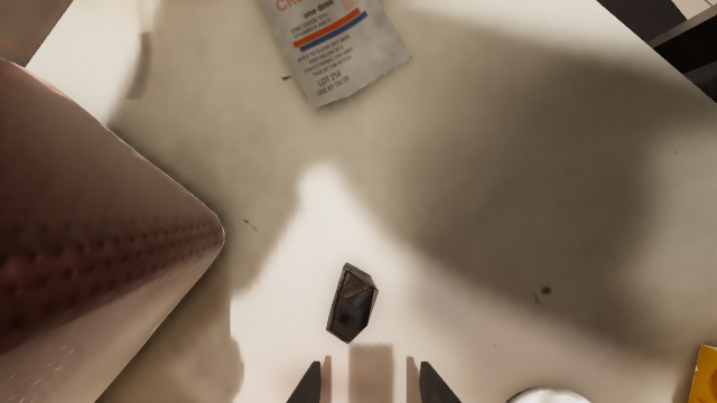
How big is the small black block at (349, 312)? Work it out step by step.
Real size ~ 4.1 cm
Opposite edges: (340, 340), (363, 271)
Size in pixels = sqrt((363 - 340)**2 + (340 - 271)**2) = 73 px
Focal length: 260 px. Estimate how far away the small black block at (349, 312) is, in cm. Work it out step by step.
Depth = focal length * real size / size in pixels = 260 * 4.1 / 73 = 14.6 cm
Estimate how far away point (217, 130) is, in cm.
15.9
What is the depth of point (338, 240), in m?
0.155
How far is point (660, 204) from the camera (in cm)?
13.8
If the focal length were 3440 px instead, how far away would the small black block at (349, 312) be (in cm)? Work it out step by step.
Depth = focal length * real size / size in pixels = 3440 * 4.1 / 73 = 193.2 cm
